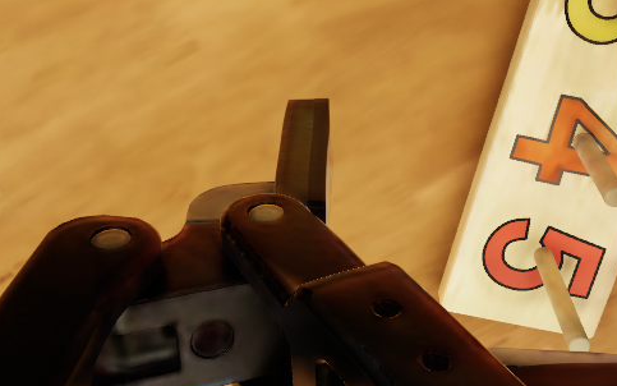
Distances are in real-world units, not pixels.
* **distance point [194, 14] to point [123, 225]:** 183 millimeters
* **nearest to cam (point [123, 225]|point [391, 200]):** Point [123, 225]
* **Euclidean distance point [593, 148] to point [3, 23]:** 181 millimeters
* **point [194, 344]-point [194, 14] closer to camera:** Point [194, 344]
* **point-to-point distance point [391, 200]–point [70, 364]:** 226 millimeters
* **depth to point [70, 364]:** 96 millimeters
